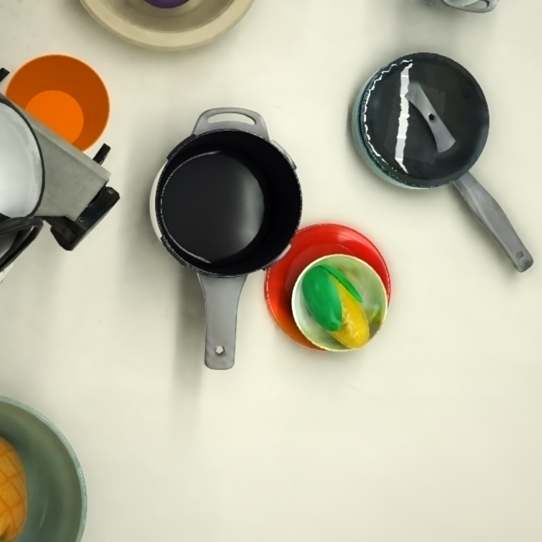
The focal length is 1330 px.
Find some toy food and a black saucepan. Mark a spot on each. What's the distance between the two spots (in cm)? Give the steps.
Toy food: at (329, 301), depth ≈ 107.1 cm
Black saucepan: at (215, 196), depth ≈ 110.0 cm
Difference across the image ≈ 12.7 cm
Depth difference = 110.0 - 107.1 = 2.9 cm
Total distance = √(difference across the image² + depth difference²) = √(12.7² + 2.9²) = 13.0 cm
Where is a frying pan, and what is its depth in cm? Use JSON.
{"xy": [481, 200], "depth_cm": 112.6}
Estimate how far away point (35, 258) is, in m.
1.07
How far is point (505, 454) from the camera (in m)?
1.16
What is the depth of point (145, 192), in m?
1.09
